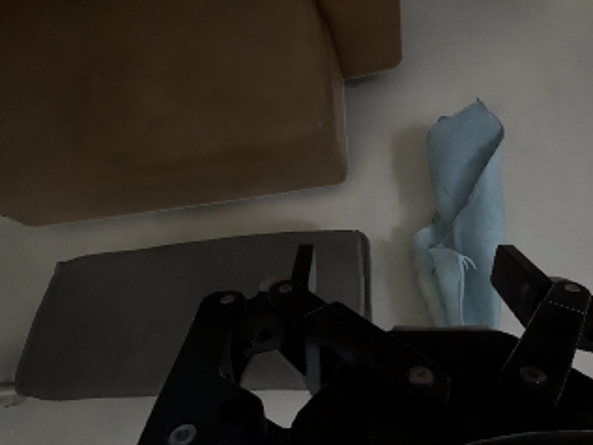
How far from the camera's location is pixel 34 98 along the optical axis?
0.512m

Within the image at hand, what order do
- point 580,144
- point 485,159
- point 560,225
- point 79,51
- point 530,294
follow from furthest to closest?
point 79,51 → point 580,144 → point 560,225 → point 485,159 → point 530,294

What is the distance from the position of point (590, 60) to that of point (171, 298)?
2.195 feet

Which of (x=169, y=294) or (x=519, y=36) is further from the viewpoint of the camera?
(x=519, y=36)

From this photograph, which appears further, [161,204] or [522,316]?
[161,204]

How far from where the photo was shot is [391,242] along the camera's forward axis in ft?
1.453

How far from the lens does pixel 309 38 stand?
0.415m

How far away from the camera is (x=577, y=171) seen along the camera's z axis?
0.394 metres

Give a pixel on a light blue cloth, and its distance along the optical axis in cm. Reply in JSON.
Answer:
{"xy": [449, 290], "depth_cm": 29.7}

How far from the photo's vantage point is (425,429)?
64 millimetres

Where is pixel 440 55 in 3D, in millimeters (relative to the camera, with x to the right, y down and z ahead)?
(246, -279, 546)

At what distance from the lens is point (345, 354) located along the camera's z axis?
0.082 m

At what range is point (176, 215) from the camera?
1.930 feet

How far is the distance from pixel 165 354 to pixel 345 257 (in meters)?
0.227

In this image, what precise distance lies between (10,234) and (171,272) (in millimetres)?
459

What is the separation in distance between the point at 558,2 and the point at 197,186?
64.9 centimetres

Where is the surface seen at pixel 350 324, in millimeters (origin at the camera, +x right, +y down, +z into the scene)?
(15, 28, 88)

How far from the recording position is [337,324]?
3.47 inches
